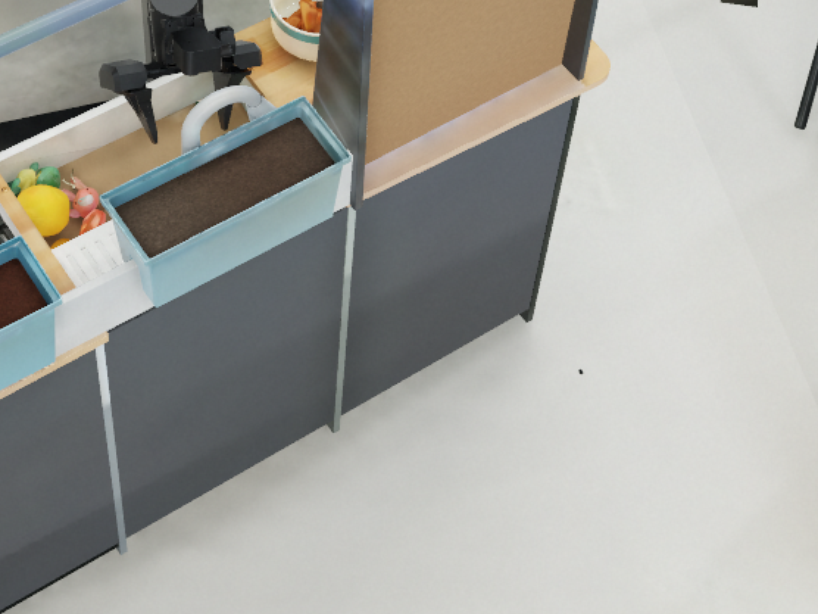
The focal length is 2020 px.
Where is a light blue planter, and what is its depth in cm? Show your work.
Location: (253, 184)
Edges: (122, 254), (342, 144)
Size in the image = sqrt((342 - 122)^2 + (254 - 144)^2) = 246 px
Physical size: about 26.7 cm
Distance = focal length * physical size / size in the image = 2020 * 26.7 / 246 = 219.2 cm
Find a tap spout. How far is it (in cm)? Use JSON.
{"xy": [237, 94], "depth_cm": 217.9}
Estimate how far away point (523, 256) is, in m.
2.77
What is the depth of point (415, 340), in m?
2.76
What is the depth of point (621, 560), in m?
2.73
